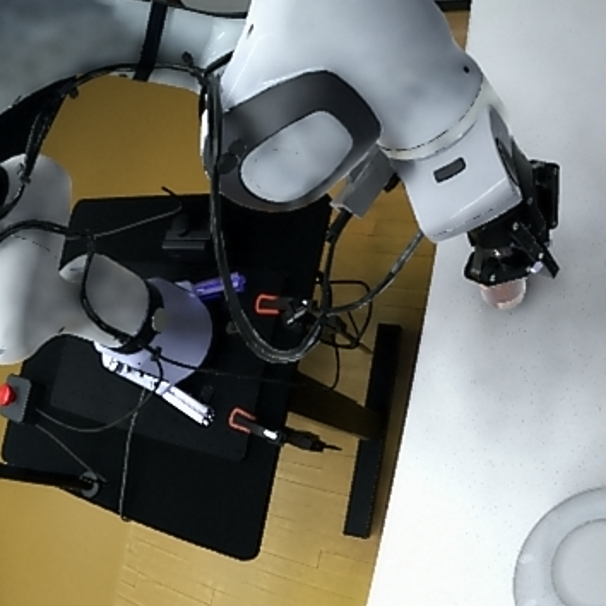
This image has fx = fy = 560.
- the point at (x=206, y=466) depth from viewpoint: 83.6 cm
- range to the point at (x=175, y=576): 167.1 cm
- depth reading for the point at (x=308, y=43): 27.7 cm
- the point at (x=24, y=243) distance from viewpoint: 55.8 cm
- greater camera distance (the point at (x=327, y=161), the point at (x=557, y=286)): the point at (x=557, y=286)
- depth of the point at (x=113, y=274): 68.9 cm
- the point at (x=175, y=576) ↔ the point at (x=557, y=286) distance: 156.3 cm
